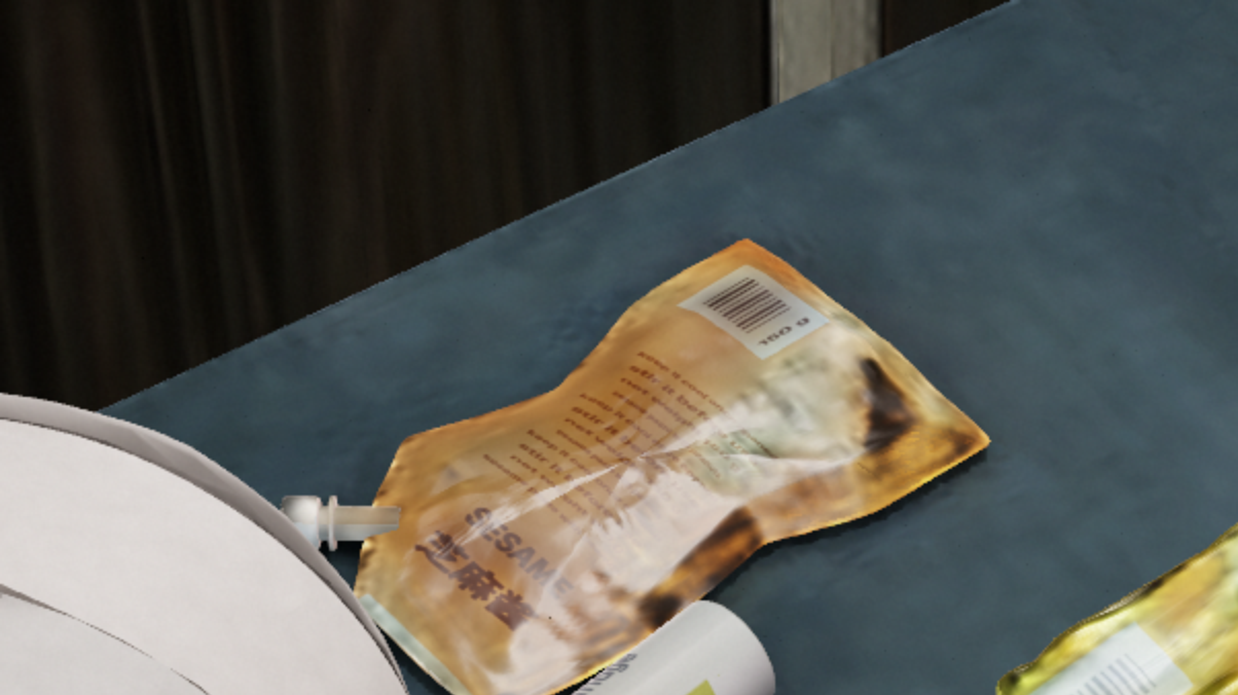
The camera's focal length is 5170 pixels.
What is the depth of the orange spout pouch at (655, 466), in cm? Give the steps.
Physical size ≈ 17.8 cm
Edges: (384, 629), (875, 334)
Apparent size = √((875 - 384)² + (629 - 334)²) = 573 px
Distance from the camera = focal length × physical size / apparent size = 5170 × 17.8 / 573 = 160.6 cm
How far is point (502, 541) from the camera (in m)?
1.500
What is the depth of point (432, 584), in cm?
149.2
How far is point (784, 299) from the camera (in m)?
1.563
